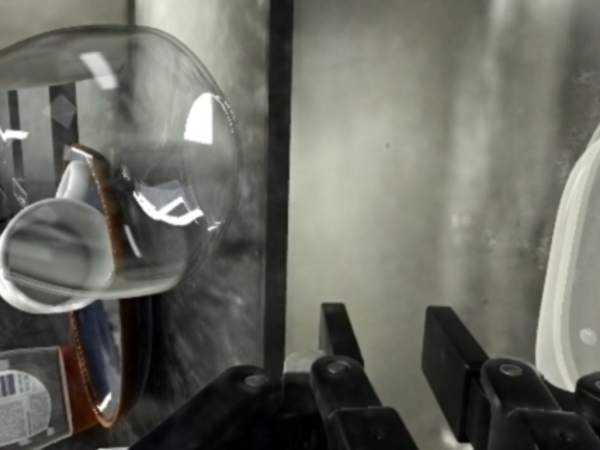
From this vantage point, how far off is the spot at x=436, y=28? Roughly 0.27 metres.
Where along the depth axis is the clear soap bottle located at x=23, y=394, counting from the camera? Roughly 0.51 metres.
The clear glass bowl located at x=156, y=163 is less than 0.3 metres from camera, true? Return a boolean. True
